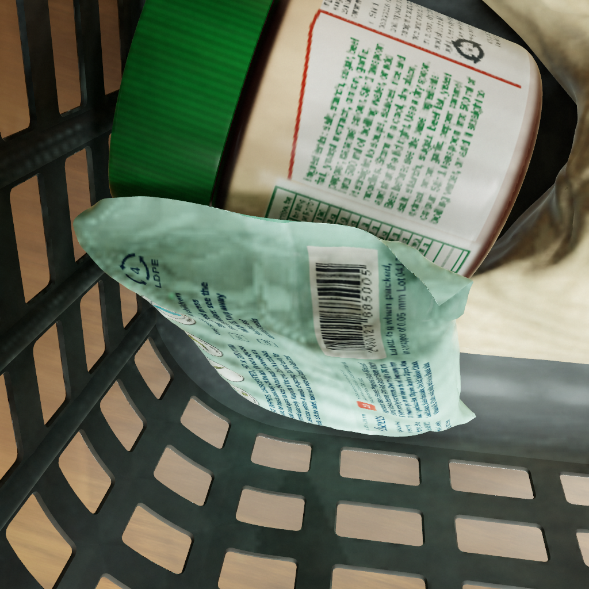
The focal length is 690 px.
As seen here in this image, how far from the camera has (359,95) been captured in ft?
0.448

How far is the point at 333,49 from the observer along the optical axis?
0.137 m

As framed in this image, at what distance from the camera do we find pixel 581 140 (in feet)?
0.500

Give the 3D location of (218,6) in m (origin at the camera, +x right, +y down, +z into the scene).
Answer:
(-0.015, -0.056, 0.135)

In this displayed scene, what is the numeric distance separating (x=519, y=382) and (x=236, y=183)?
0.451ft

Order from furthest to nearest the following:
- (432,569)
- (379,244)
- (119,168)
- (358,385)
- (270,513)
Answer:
(270,513) → (432,569) → (358,385) → (119,168) → (379,244)

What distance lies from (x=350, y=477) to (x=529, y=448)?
8.9 centimetres

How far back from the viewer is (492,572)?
0.629 feet

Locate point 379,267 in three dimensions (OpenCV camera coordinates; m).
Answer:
(0.016, -0.005, 0.127)

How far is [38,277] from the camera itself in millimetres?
271

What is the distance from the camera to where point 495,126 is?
13.9 centimetres

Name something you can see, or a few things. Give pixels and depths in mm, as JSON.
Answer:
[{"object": "teal wet wipes pack", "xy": [322, 285], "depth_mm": 133}]

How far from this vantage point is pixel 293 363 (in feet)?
0.570

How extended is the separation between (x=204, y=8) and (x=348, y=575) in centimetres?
27.1

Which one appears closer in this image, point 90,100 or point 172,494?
point 90,100

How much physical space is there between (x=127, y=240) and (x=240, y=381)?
70 mm

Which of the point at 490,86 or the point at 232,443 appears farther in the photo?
the point at 232,443

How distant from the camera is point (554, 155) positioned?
200 mm
